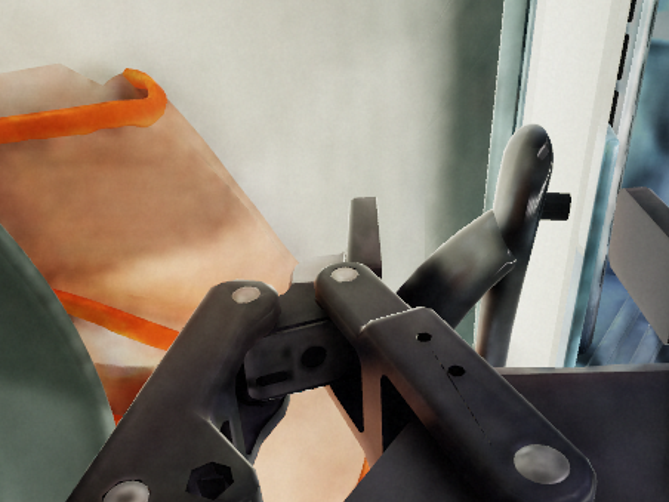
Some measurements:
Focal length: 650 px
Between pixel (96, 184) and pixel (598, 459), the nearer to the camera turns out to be pixel (598, 459).
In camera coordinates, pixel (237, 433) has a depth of 10.6 cm.
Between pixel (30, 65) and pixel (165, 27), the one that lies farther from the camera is pixel (165, 27).
